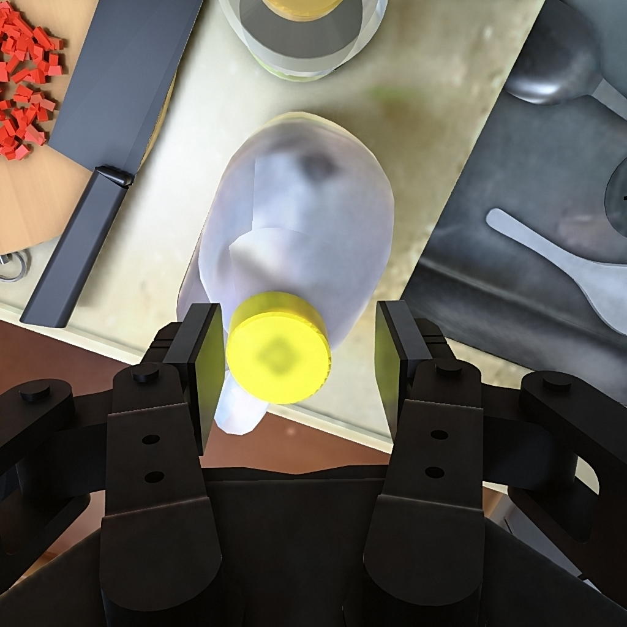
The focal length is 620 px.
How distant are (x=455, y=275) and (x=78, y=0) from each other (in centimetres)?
46.6

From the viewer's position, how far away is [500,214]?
2.216 ft

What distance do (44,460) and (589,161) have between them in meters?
0.685

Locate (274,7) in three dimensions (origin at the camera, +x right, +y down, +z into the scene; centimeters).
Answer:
(-1.2, -9.8, 19.9)

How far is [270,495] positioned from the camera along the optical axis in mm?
85

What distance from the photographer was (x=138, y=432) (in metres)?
0.090

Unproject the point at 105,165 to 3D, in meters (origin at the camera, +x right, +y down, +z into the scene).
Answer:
(-0.137, -0.098, 0.409)

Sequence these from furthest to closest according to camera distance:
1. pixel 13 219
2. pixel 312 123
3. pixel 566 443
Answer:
pixel 13 219 → pixel 312 123 → pixel 566 443

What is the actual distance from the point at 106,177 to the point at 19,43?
0.091 metres

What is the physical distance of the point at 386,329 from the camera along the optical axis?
0.143 meters

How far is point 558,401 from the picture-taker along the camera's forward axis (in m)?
0.106

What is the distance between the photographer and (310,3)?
0.631ft

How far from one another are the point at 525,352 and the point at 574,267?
0.696ft

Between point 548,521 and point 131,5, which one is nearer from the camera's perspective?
point 548,521

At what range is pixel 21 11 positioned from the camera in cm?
38.0

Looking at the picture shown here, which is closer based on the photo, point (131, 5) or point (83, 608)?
point (83, 608)

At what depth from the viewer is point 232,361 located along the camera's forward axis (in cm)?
21.0
